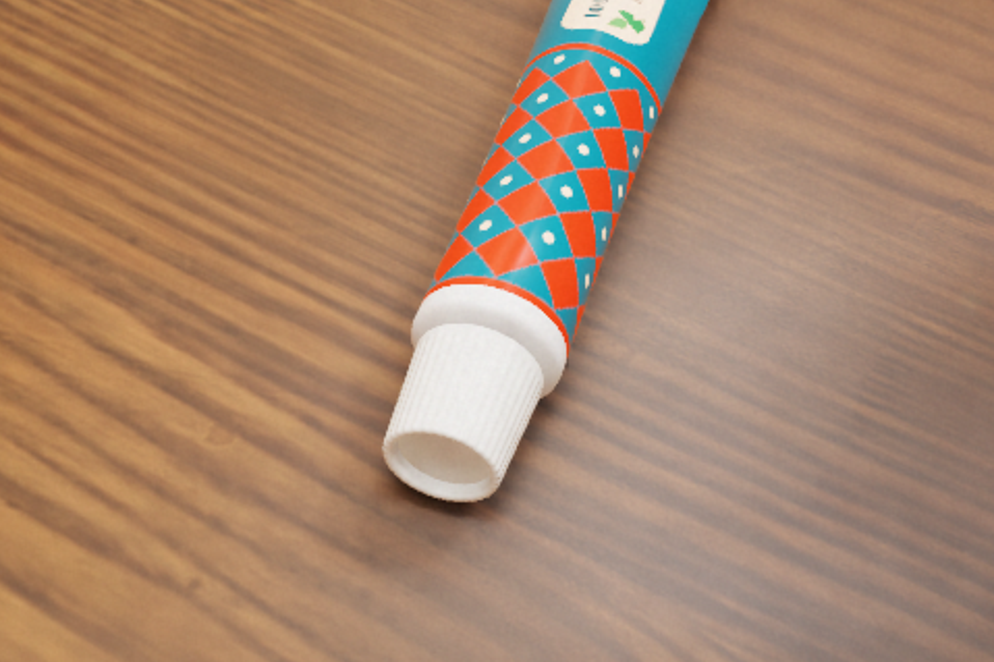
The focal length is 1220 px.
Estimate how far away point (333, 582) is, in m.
0.155
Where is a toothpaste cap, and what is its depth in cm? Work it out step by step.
Position in the image: (445, 420)
Opposite edges: (434, 498), (492, 330)
Apparent size = √((492 - 434)² + (498 - 330)²) = 178 px
Physical size ≈ 2.3 cm
Depth = focal length × physical size / apparent size = 1220 × 2.3 / 178 = 15.8 cm
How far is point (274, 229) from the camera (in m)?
0.191
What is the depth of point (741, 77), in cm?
23.2
